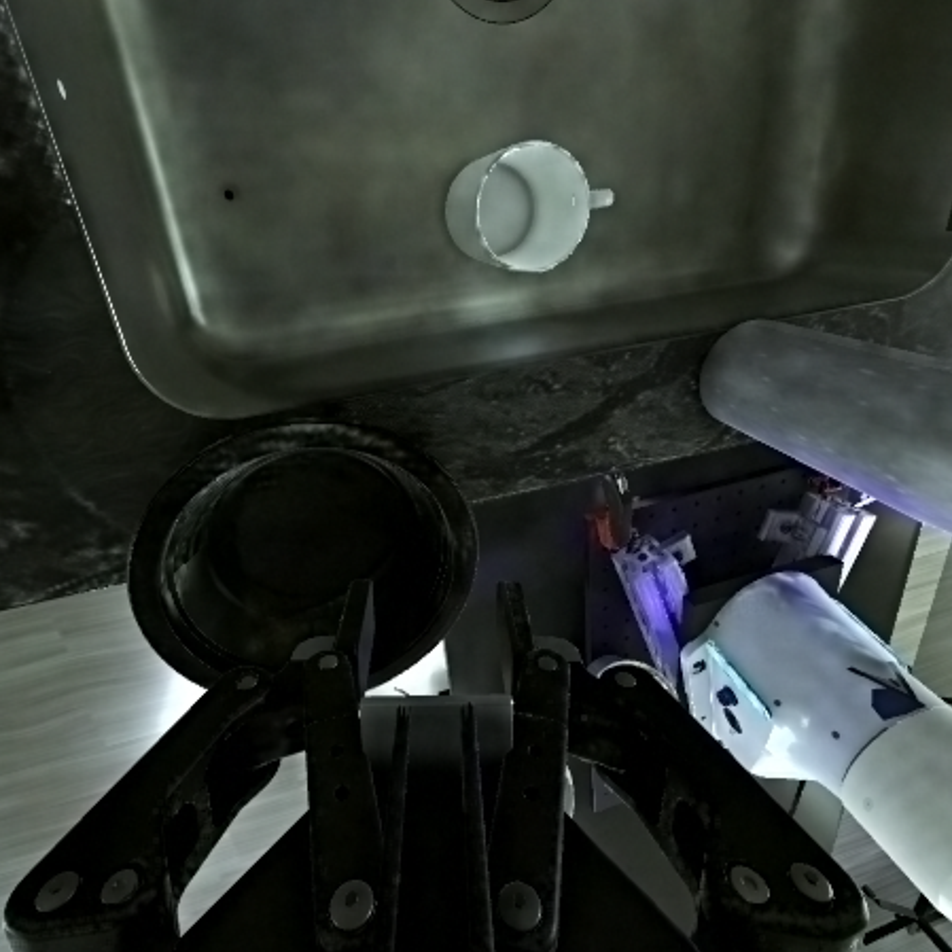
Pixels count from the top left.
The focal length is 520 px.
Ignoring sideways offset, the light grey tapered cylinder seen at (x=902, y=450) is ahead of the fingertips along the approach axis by 4.8 centimetres.
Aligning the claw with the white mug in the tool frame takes 7.3 centimetres to the right and 15.7 centimetres up.
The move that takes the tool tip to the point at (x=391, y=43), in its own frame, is 3.3 centimetres to the left, 26.6 centimetres up and 25.0 centimetres forward.
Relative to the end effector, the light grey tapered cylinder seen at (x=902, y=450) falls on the right.
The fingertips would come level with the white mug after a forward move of 27.9 centimetres.
